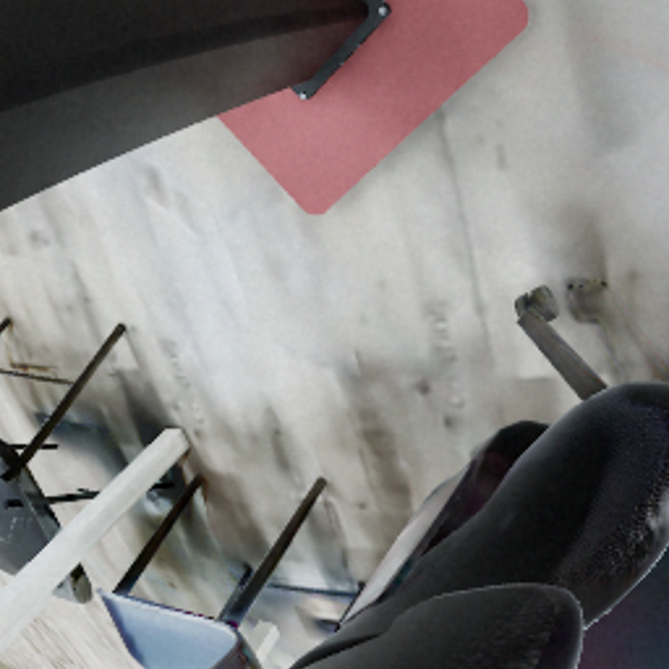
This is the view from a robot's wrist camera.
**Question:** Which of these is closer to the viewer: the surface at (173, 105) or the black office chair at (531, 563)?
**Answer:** The black office chair at (531, 563)

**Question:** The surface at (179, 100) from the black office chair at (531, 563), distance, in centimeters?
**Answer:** About 48.6 cm

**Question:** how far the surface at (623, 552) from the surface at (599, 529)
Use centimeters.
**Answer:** About 2.9 cm

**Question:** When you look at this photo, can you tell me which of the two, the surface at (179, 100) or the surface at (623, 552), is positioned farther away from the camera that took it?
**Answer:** The surface at (179, 100)

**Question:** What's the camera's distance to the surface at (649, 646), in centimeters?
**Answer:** About 57.2 cm

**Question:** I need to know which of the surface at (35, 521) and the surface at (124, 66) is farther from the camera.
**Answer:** The surface at (35, 521)

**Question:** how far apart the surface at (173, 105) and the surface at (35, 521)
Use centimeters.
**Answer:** About 96.3 cm

